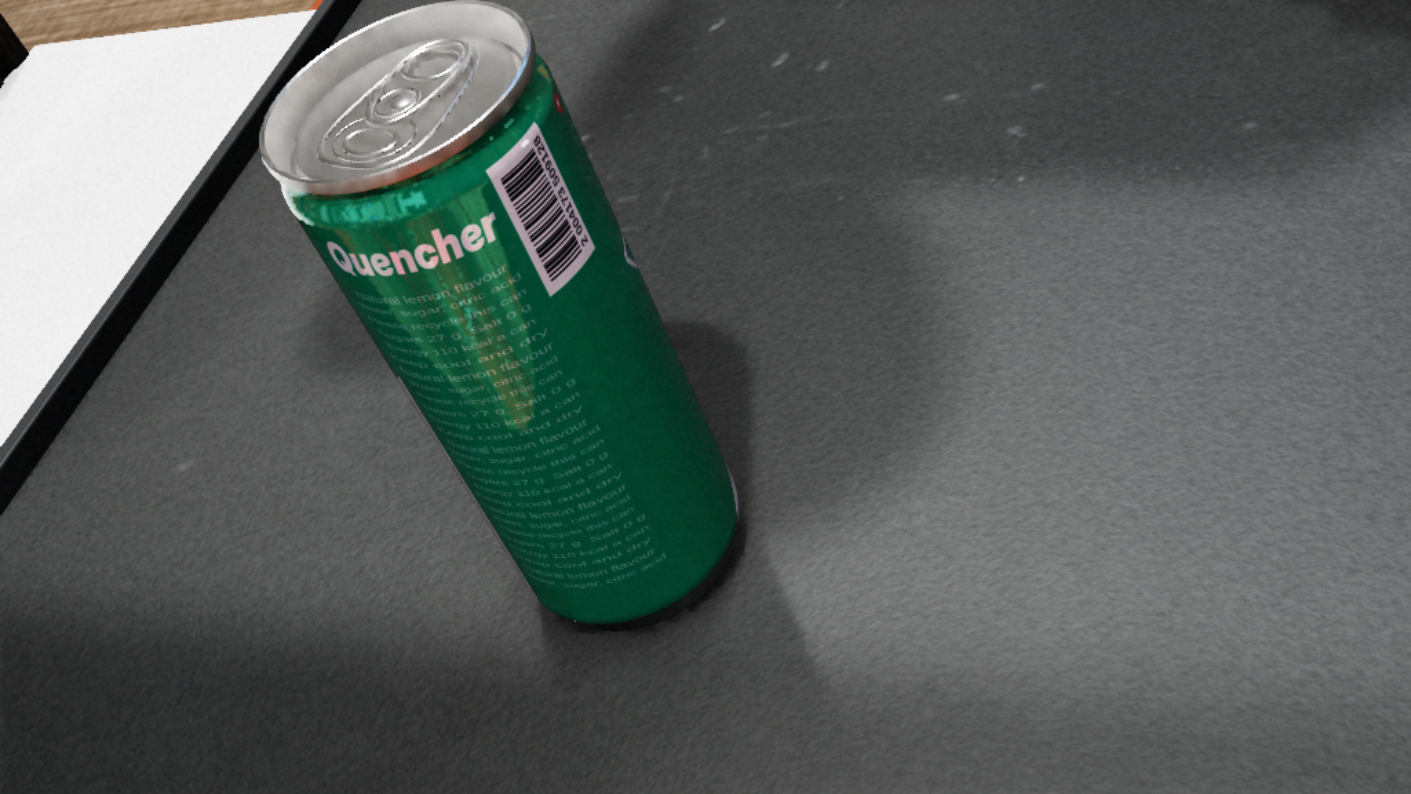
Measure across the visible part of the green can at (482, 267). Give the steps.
Real size ≈ 13.6 cm
Opposite edges: (362, 27), (659, 621)
Apparent size = √((659 - 362)² + (621 - 27)²) = 664 px
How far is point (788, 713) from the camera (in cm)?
32.8
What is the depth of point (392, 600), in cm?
38.5
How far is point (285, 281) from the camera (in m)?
0.492
